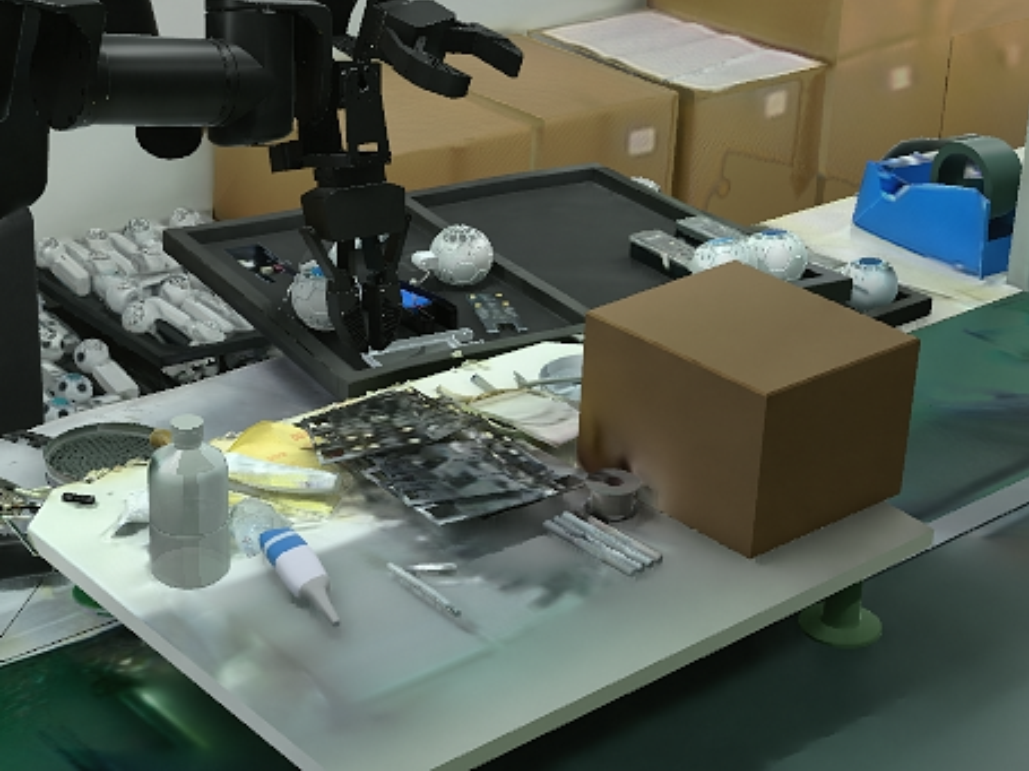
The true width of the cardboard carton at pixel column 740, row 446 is 28 cm.
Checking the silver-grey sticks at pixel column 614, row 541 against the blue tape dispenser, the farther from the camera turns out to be the blue tape dispenser.
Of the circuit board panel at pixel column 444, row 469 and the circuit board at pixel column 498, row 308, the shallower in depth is the circuit board panel.
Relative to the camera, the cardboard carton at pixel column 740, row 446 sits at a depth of 157 cm.
